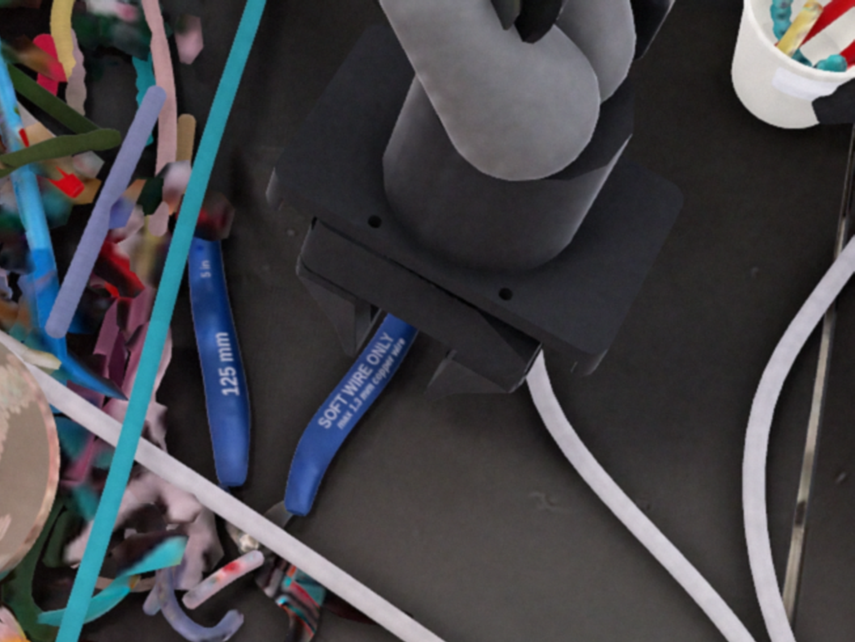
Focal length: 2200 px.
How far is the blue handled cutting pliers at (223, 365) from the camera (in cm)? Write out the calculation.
Physical span ≈ 1.3 cm
Edge pixels: (201, 368), (241, 363)
Span in pixels = √((241 − 201)² + (368 − 363)²) = 40 px
Depth = focal length × physical span ÷ span in pixels = 2200 × 1.3 ÷ 40 = 71.5 cm
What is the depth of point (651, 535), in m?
0.696
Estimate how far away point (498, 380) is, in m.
0.609
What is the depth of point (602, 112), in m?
0.565
